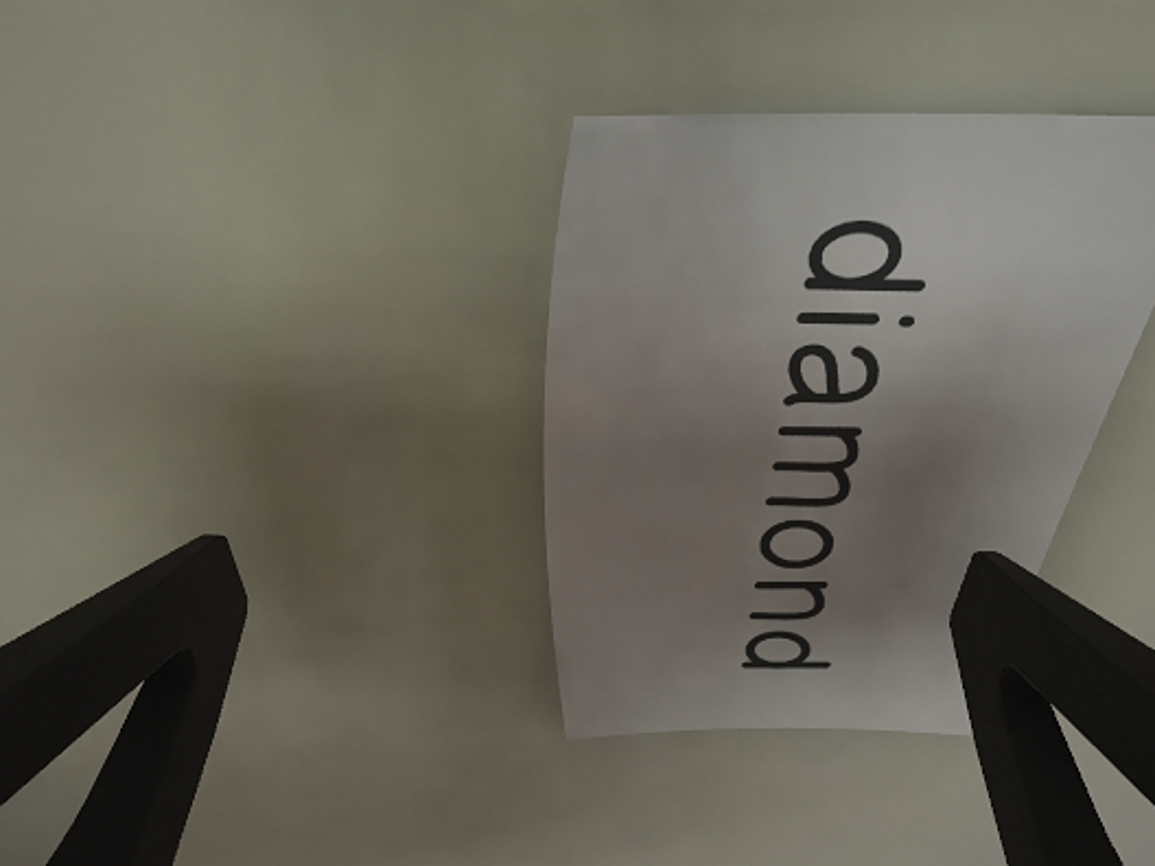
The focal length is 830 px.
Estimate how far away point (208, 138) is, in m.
0.111
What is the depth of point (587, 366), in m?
0.128
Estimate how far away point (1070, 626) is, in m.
0.087
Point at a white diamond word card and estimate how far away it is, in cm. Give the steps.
Location: (932, 340)
Endpoints: (544, 426), (1099, 426)
Size in the image = 1099 - 544 = 555 px
Real size ≈ 9.0 cm
Distance = focal length * real size / size in the image = 830 * 9.0 / 555 = 13.5 cm
